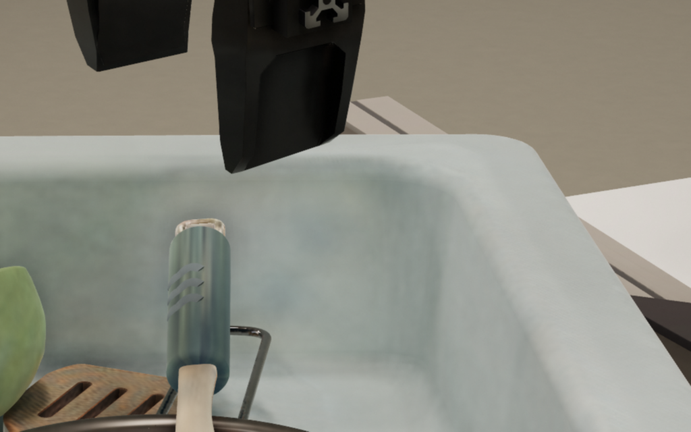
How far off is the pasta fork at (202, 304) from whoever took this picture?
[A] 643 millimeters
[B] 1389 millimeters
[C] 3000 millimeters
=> [A]
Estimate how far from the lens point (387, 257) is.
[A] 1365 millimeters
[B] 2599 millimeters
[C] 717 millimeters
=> [C]
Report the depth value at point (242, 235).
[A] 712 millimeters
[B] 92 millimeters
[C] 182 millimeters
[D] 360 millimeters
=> [A]
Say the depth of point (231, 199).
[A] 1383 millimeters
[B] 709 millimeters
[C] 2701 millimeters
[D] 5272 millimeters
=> [B]
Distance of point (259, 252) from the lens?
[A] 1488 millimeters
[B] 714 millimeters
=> [B]
